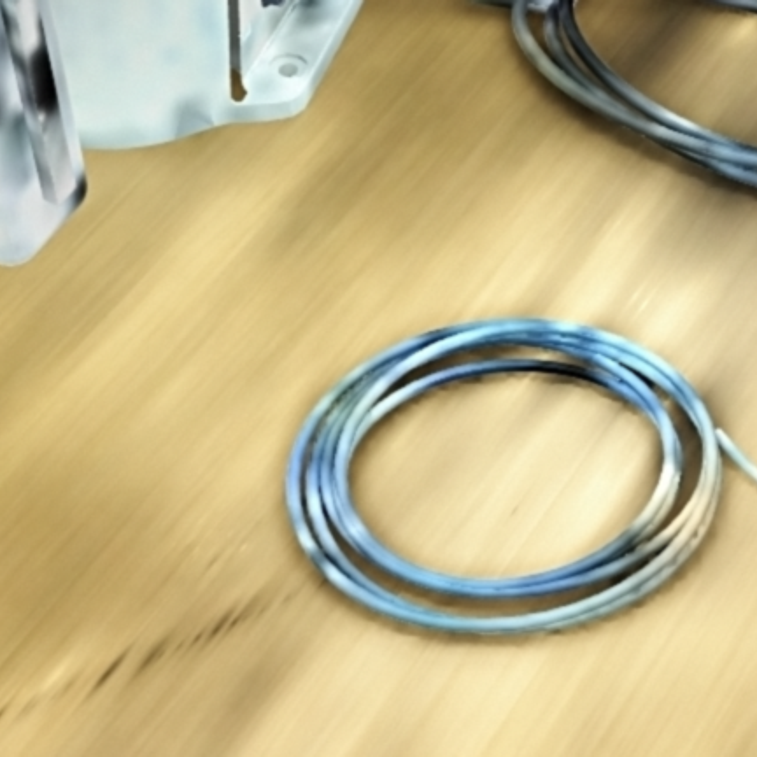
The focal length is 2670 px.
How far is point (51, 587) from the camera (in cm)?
95.8
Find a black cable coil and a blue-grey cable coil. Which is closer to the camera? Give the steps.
Black cable coil: at (736, 165), depth ≈ 110.7 cm
Blue-grey cable coil: at (686, 533), depth ≈ 97.4 cm
Depths: 97.4 < 110.7
Answer: blue-grey cable coil
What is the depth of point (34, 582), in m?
0.96
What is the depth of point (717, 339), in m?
1.06
